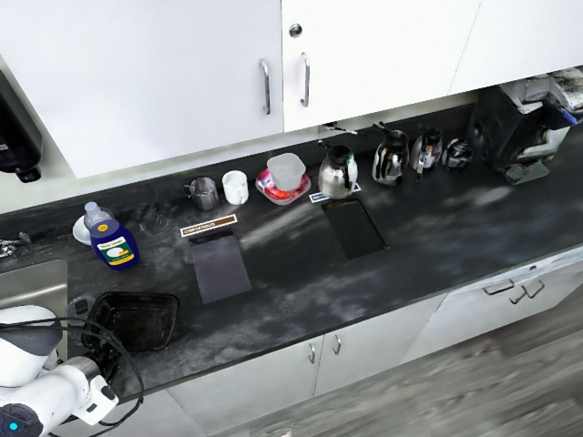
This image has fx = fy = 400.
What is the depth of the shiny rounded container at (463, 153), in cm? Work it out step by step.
Physical size ≈ 11.7 cm
Edges: (449, 170), (465, 140)
Size in pixels = sqrt((465 - 449)^2 + (170 - 140)^2) = 34 px
Depth = focal length * physical size / size in pixels = 400 * 11.7 / 34 = 137.6 cm
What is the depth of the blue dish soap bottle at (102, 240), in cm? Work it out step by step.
Physical size ≈ 11.0 cm
Edges: (93, 250), (121, 224)
Size in pixels = sqrt((121 - 93)^2 + (250 - 224)^2) = 38 px
Depth = focal length * physical size / size in pixels = 400 * 11.0 / 38 = 115.8 cm
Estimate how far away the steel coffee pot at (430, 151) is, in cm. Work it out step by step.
Physical size ≈ 18.5 cm
Edges: (419, 181), (431, 127)
Size in pixels = sqrt((431 - 419)^2 + (181 - 127)^2) = 55 px
Depth = focal length * physical size / size in pixels = 400 * 18.5 / 55 = 134.5 cm
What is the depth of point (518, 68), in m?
0.968
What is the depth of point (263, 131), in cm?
85.2
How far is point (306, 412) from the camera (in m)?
1.746
